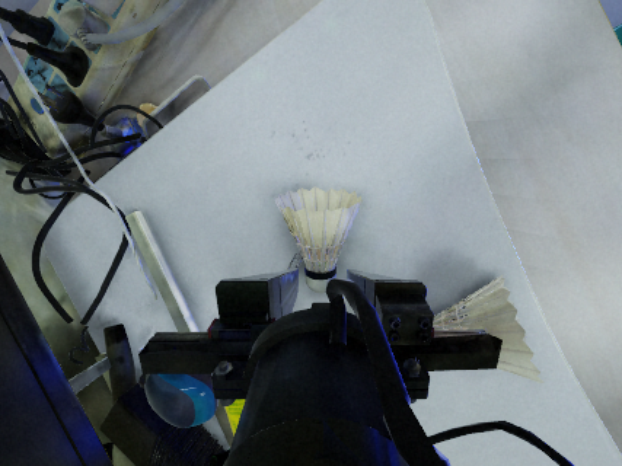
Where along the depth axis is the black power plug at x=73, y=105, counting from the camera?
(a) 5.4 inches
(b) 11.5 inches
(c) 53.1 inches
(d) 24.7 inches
b
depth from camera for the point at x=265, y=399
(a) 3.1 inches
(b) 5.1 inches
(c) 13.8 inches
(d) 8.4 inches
a
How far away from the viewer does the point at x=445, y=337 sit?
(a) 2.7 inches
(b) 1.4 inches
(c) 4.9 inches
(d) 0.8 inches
c
